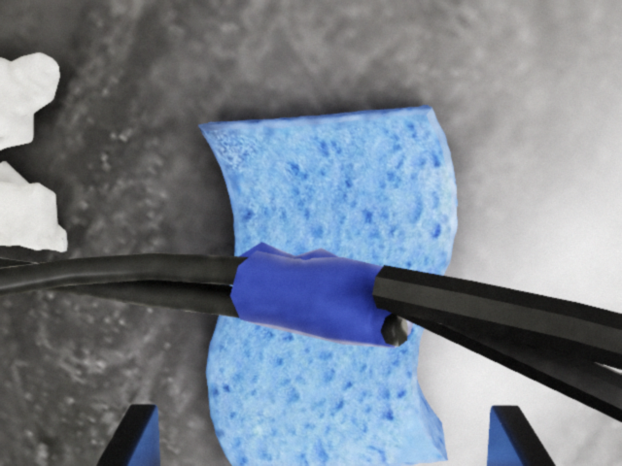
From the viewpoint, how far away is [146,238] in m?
0.225

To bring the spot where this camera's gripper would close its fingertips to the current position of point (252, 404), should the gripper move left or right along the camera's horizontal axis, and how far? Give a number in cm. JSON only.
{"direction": "left", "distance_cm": 2.2}

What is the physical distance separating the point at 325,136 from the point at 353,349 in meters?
0.066

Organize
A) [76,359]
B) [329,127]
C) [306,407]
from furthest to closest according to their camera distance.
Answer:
[76,359]
[306,407]
[329,127]

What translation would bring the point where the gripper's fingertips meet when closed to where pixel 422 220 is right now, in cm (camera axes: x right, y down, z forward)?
(3.0, -5.6, 0.7)

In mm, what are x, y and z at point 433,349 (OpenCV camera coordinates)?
(43, 41, 233)

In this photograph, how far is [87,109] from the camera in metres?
0.215

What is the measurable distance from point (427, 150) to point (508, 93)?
43 millimetres

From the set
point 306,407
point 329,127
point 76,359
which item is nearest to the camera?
point 329,127

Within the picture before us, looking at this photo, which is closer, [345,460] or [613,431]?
[345,460]

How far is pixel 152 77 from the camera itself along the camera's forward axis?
213mm

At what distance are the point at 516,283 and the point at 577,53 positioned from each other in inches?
3.05

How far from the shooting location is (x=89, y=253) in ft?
0.742

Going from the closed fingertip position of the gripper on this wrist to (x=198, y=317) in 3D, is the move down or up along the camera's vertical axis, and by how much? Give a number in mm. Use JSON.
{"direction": "up", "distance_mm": 23}

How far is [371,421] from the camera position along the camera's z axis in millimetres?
211

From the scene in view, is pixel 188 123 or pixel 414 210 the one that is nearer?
pixel 414 210

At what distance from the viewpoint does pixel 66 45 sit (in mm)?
211

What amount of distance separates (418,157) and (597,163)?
0.068m

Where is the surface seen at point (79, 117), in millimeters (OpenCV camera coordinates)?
(-75, -37, 216)

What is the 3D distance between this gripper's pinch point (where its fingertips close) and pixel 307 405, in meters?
0.023

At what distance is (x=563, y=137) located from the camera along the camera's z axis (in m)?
0.216

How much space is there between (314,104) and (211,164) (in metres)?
0.039

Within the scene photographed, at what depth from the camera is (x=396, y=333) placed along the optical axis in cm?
7.0

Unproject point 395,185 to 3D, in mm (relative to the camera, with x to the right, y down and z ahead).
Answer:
(25, -14, 194)

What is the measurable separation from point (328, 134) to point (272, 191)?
23 mm

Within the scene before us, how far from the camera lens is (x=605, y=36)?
209 millimetres
